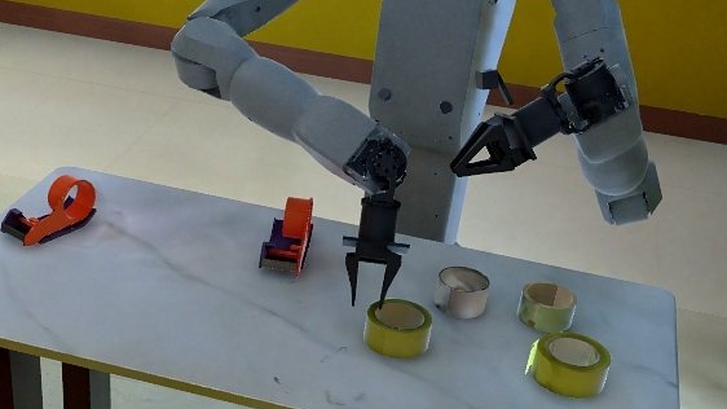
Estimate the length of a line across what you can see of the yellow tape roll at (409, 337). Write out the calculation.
True span ≈ 10.3 cm
Opposite edges: (364, 323), (430, 334)
Span in the image = √((430 − 364)² + (334 − 323)²) = 67 px
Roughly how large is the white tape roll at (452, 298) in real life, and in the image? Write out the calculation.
True span ≈ 8.3 cm
Opposite edges: (436, 287), (486, 297)
Span in the image = √((486 − 436)² + (297 − 287)²) = 51 px
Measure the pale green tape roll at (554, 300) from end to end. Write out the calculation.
True span ≈ 8.9 cm
Opposite edges: (520, 300), (574, 313)
Span in the image = √((574 − 520)² + (313 − 300)²) = 56 px
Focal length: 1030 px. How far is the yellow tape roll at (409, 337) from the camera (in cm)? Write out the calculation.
Depth = focal length × true span ÷ span in the image = 1030 × 10.3 ÷ 67 = 158.3 cm
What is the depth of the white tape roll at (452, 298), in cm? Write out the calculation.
Depth = focal length × true span ÷ span in the image = 1030 × 8.3 ÷ 51 = 167.6 cm
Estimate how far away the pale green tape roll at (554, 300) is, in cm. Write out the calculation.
Depth = focal length × true span ÷ span in the image = 1030 × 8.9 ÷ 56 = 163.7 cm
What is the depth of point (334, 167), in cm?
162.8
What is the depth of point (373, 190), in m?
1.59
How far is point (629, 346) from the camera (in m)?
1.68
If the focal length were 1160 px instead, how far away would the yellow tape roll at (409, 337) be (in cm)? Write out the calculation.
Depth = focal length × true span ÷ span in the image = 1160 × 10.3 ÷ 67 = 178.3 cm
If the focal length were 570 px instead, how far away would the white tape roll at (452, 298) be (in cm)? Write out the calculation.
Depth = focal length × true span ÷ span in the image = 570 × 8.3 ÷ 51 = 92.8 cm
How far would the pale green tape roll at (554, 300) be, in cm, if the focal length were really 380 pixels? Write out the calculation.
Depth = focal length × true span ÷ span in the image = 380 × 8.9 ÷ 56 = 60.4 cm
